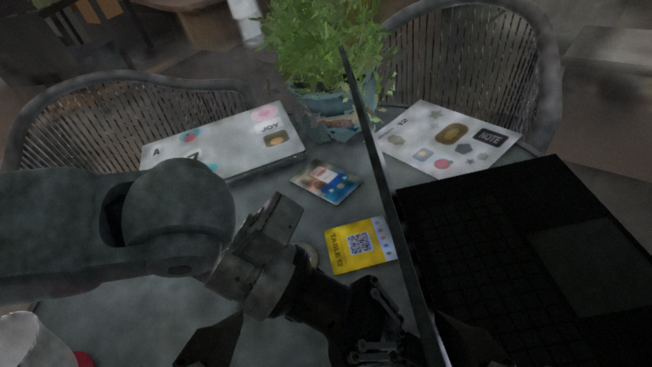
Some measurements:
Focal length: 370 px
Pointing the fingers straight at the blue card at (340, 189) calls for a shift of 1.6 centimetres right and 1.5 centimetres up.
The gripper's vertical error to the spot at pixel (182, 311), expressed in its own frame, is 13.3 centimetres down.
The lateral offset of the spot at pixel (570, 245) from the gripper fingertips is 27.4 centimetres right.
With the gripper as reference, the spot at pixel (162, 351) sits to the left.
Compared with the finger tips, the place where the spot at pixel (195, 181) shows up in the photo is higher.
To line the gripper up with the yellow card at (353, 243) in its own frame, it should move 3.2 centimetres right and 5.0 centimetres down.
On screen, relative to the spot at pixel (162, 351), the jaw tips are higher.
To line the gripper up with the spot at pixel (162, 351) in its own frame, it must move 16.5 centimetres down.
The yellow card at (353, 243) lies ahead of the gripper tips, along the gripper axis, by 30.6 centimetres.
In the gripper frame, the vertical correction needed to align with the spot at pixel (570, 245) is 2.7 centimetres down.
